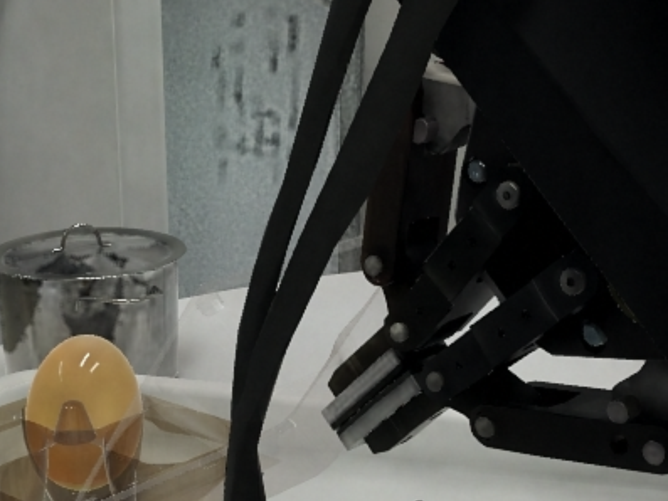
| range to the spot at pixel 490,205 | 35.3 cm |
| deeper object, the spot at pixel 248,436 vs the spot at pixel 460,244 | the spot at pixel 460,244 |
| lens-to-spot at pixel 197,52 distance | 130.0 cm |
